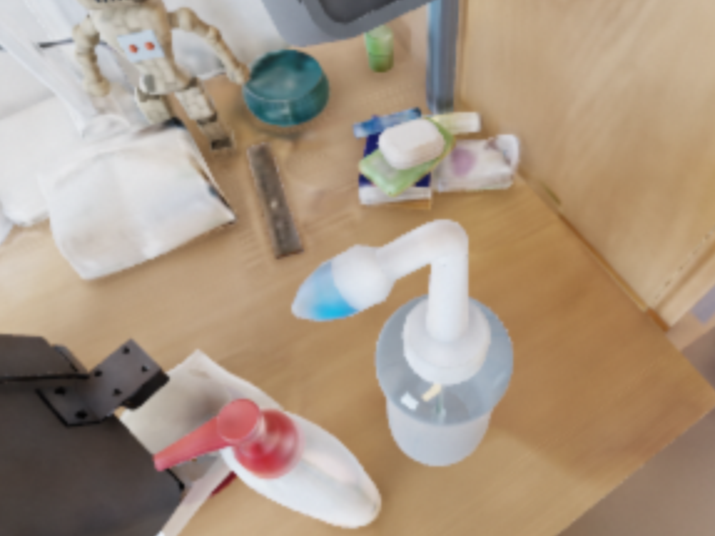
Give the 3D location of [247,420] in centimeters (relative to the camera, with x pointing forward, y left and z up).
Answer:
(18.6, 3.6, -5.5)

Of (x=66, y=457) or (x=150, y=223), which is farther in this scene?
(x=150, y=223)

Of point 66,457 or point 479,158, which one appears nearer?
point 66,457

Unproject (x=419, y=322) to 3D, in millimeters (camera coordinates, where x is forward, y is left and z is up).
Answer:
(216, -30, -24)

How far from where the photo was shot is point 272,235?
0.459 metres

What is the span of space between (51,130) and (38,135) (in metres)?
0.011

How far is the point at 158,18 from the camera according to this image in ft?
1.328

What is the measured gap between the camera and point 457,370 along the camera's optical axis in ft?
0.667

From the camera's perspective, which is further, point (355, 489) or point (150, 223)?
point (150, 223)

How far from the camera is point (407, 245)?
0.146 m

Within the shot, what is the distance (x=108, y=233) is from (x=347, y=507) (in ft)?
0.999

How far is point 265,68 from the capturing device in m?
0.531

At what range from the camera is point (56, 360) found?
0.983ft

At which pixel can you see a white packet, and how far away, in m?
(98, 228), 0.428 m

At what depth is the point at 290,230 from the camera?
0.460m

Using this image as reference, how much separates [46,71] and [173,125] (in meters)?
0.103

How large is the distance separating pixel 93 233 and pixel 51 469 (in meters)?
0.240

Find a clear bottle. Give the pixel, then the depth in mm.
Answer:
[469, 405], 216 mm

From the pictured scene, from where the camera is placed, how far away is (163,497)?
0.250 metres
